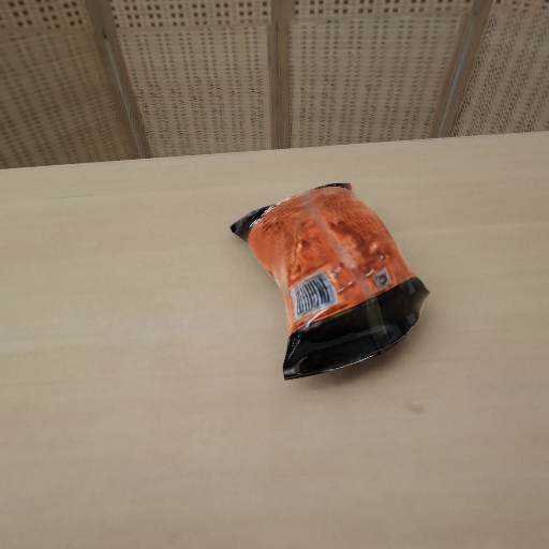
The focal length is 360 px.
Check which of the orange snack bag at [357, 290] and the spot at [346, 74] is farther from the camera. spot at [346, 74]
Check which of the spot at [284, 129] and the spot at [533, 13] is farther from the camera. spot at [284, 129]
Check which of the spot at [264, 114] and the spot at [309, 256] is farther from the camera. spot at [264, 114]
